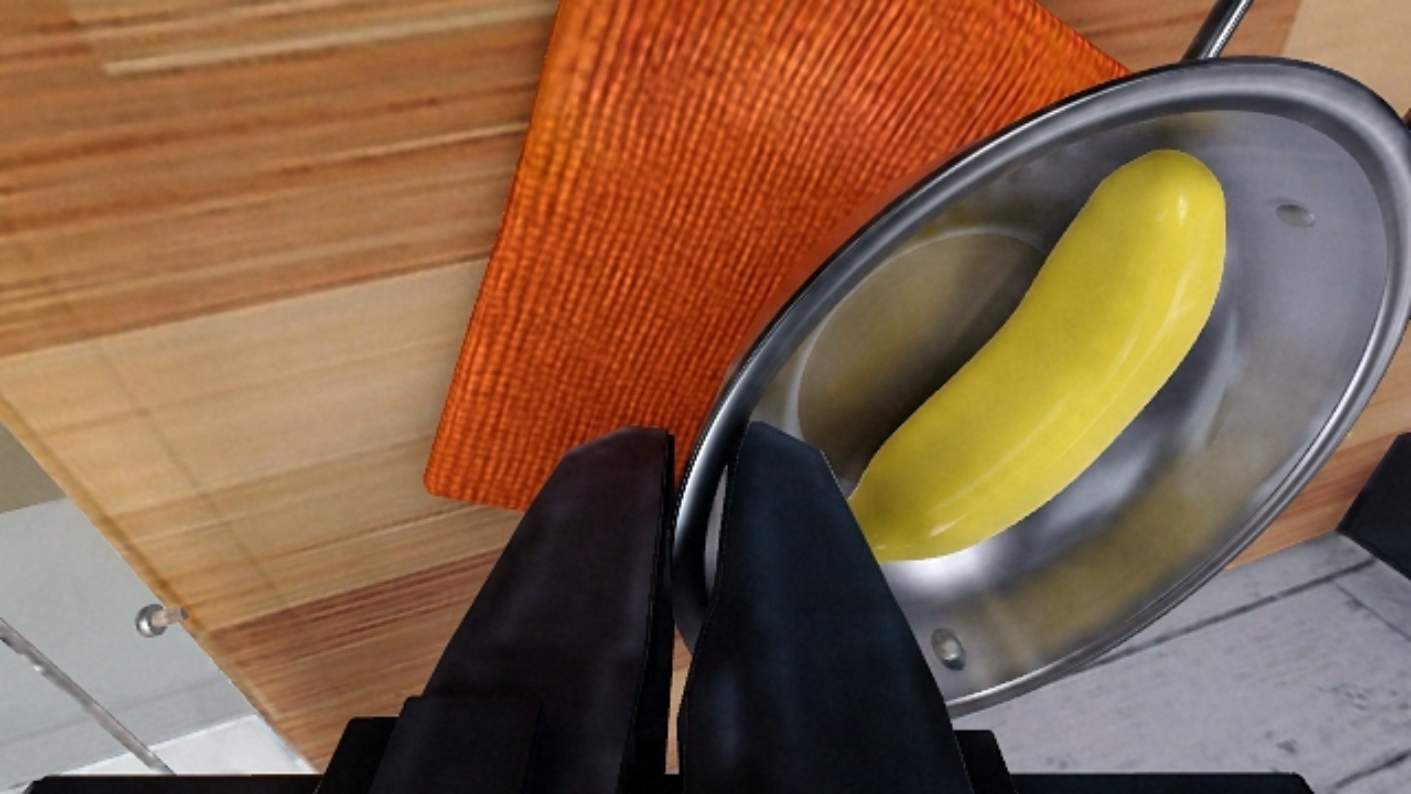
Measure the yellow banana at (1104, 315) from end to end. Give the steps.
Real span ~ 6.1 cm
Endpoints: (900, 562), (1217, 181)
Span in pixels = sqrt((1217 - 900)**2 + (562 - 181)**2) = 496 px
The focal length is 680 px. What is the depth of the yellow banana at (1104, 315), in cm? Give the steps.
Distance from the camera = focal length * real span / span in pixels = 680 * 6.1 / 496 = 8.4 cm
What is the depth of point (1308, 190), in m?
0.077
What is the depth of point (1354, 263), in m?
0.081
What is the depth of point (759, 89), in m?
0.099
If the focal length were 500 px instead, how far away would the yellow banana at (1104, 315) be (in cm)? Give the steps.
Distance from the camera = focal length * real span / span in pixels = 500 * 6.1 / 496 = 6.1 cm
